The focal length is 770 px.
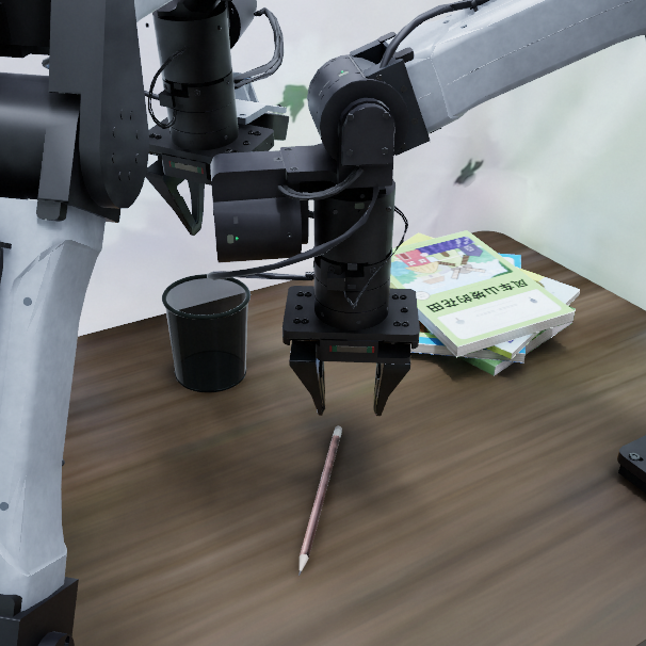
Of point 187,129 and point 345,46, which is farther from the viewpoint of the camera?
point 345,46

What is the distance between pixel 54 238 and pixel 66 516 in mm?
362

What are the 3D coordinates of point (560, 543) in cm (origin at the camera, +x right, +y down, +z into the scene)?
(19.6, 18.2, 63.9)

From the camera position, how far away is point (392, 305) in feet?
1.961

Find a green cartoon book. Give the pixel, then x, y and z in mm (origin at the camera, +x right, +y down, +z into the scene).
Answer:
(465, 304), at (160, -21, 870)

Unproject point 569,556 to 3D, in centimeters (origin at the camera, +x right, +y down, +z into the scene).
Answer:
(20.0, 19.0, 62.7)

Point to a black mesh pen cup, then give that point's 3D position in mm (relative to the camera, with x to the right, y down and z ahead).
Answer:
(203,316), at (-116, -7, 745)

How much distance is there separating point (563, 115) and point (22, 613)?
0.858 meters

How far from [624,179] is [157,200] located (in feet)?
1.821

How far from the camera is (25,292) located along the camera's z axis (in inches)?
14.29

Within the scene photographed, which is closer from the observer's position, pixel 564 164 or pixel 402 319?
pixel 402 319

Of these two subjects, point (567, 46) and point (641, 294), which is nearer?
point (567, 46)

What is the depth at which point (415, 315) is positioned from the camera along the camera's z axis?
58.7 cm

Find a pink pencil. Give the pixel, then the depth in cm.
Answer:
(310, 533), 63.0 cm

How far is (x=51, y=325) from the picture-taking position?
37.5 cm

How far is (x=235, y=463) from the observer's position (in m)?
0.710

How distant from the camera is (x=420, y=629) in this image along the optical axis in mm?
564

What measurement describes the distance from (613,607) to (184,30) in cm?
54.0

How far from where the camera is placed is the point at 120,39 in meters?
0.365

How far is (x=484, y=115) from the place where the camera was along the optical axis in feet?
3.429
